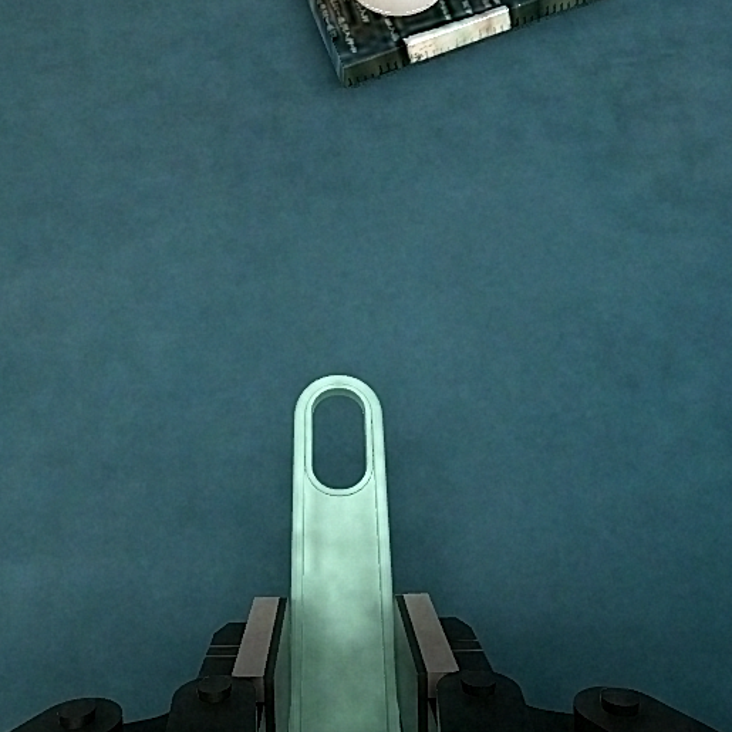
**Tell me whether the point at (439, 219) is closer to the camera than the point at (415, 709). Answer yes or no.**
No.

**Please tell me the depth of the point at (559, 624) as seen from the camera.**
0.229 m, roughly.

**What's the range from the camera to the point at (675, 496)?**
Approximately 0.244 m.

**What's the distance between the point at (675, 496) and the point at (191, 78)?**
About 0.229 m.

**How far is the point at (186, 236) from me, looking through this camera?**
I'd say 0.263 m.

